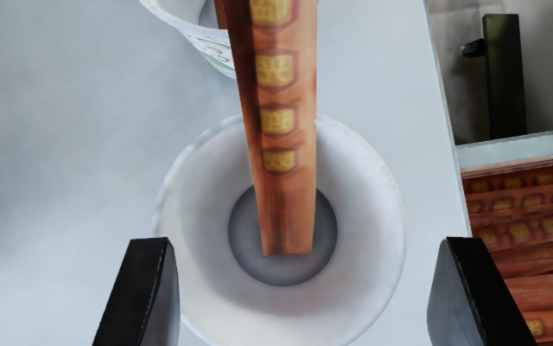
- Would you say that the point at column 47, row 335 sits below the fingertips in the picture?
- Yes.
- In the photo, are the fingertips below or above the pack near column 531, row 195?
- Below.
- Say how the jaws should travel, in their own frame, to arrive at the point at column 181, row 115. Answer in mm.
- 59 mm left, 68 mm down and 207 mm forward.
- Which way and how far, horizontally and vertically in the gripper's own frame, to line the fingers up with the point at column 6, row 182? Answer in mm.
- 159 mm left and 100 mm down.
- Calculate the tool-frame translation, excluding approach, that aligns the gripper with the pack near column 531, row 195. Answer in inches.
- 7.7 in right and 6.8 in down.
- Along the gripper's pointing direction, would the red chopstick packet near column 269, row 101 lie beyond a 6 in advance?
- No.
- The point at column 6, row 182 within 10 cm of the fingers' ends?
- No.
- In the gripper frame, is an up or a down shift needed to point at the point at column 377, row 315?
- Down.
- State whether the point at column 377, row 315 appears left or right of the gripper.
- Right.
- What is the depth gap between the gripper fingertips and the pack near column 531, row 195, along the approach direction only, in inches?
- 11.1 in.
